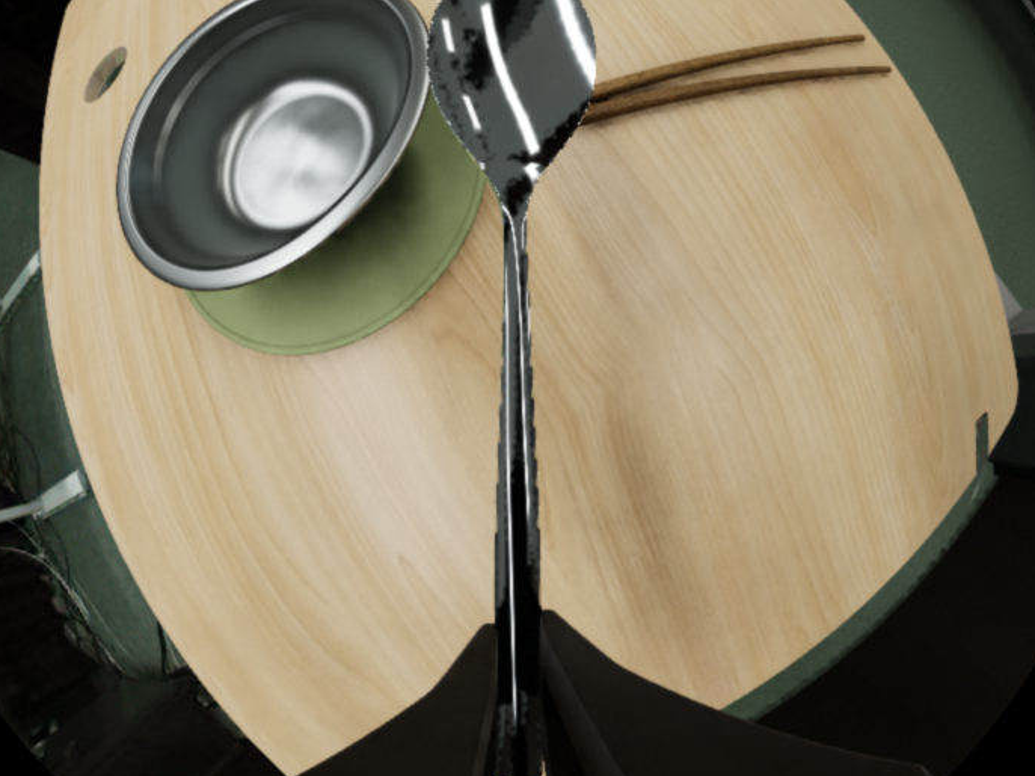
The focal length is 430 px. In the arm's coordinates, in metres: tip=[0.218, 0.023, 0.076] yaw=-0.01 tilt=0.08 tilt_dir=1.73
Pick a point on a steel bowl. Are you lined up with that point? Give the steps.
Steel bowl: pixel (237, 157)
Where the gripper would land: (512, 507)
Error right in the picture ≈ -0.128 m
Error up in the picture ≈ 0.152 m
Picture right, in the arm's axes = (cos(yaw), sin(yaw)) = (cos(-0.01), sin(-0.01)) = (1.000, -0.010)
Picture up, in the arm's axes = (-sin(yaw), cos(yaw)) = (0.010, 1.000)
Move = error right × picture right + error up × picture up = -0.128 × (1.000, -0.010) + 0.152 × (0.010, 1.000) = (-0.126, 0.153) m
Target = tip + move = (0.218, 0.023) + (-0.126, 0.153) = (0.092, 0.176) m
Length of the move = √((-0.126)² + 0.153²) = 0.198 m
Lined up (within 0.02 m)? 0.198 ≥ 0.02, so no
